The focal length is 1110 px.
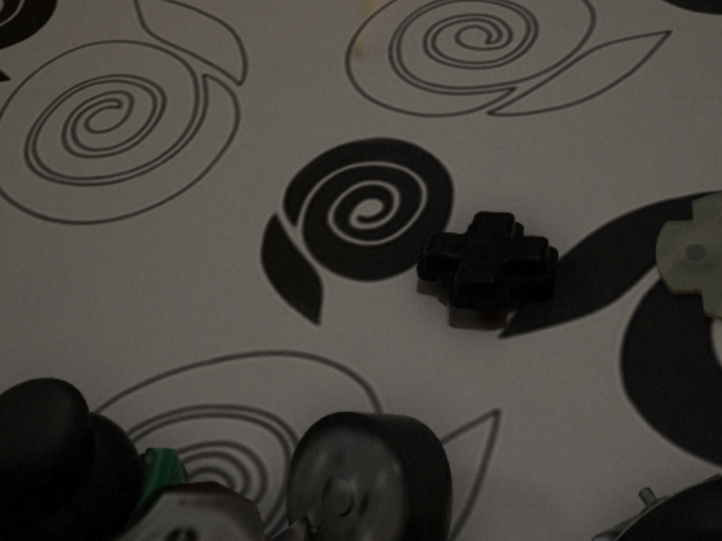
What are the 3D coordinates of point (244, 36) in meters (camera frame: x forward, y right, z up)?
(0.294, -0.031, 0.062)

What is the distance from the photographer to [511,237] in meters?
0.219

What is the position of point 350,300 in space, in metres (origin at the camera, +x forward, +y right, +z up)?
(0.225, -0.002, -0.006)

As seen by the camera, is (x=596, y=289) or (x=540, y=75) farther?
(x=540, y=75)

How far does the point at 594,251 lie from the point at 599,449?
0.047 m

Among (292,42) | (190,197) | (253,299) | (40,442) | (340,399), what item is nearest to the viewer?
(40,442)

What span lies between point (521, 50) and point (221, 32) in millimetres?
82

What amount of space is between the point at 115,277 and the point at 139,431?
4.3 centimetres

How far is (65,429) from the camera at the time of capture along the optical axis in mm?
171

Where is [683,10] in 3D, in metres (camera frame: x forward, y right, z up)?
(0.269, 0.079, 0.064)

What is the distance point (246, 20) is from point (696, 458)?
173 mm

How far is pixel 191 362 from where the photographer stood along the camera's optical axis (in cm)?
22.1

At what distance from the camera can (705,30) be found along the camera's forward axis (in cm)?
26.3

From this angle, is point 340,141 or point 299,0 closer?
point 340,141

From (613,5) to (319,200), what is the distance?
9.3 centimetres

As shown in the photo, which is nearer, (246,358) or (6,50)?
(246,358)

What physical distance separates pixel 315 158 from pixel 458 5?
0.211ft

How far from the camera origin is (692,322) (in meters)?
0.206

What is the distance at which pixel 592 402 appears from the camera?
0.198 meters

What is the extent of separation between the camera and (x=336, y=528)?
17.1 cm

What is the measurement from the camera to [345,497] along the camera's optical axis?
0.558 ft

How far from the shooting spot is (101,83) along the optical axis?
0.952ft

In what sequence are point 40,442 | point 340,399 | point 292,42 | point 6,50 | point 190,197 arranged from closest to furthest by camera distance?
point 40,442
point 340,399
point 190,197
point 292,42
point 6,50
